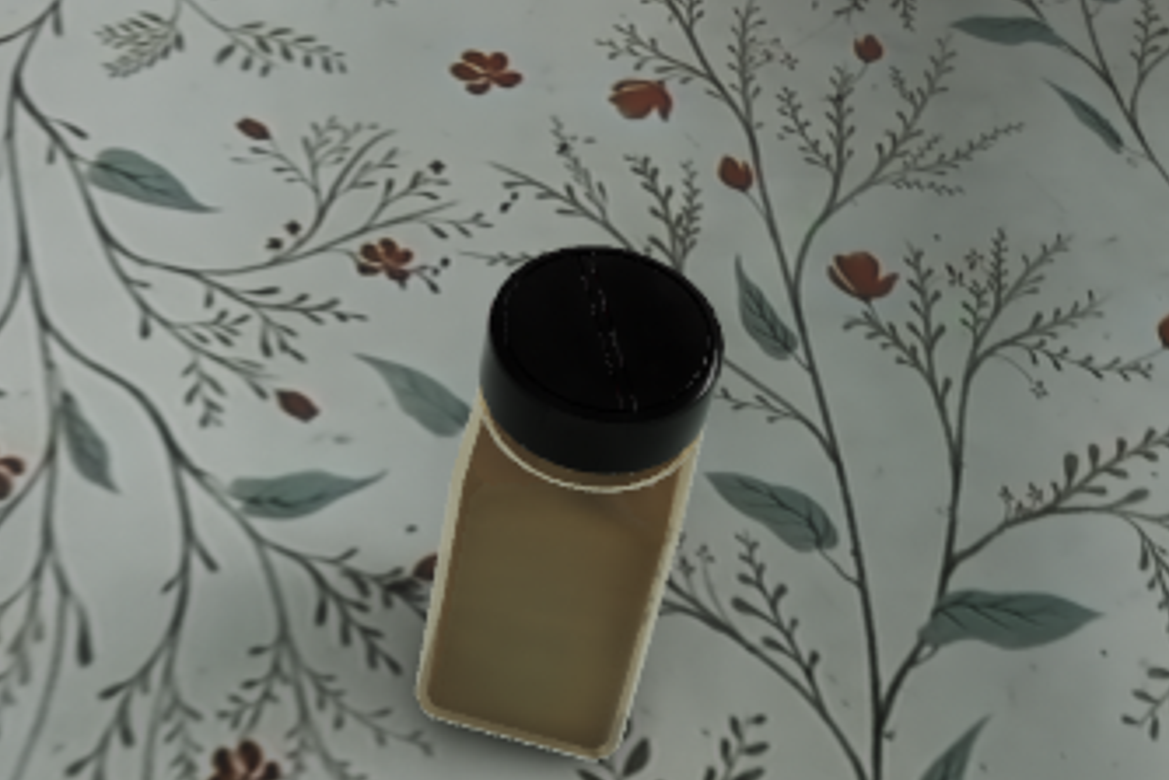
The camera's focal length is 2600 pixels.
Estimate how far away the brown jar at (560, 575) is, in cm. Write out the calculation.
Actual size ≈ 4.2 cm
Edges: (437, 547), (661, 599)
Size in pixels = √((661 - 437)² + (599 - 547)²) = 230 px
Distance = focal length · actual size / size in pixels = 2600 · 4.2 / 230 = 47.5 cm
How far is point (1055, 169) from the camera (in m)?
0.646
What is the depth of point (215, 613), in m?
0.543
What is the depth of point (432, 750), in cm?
52.5
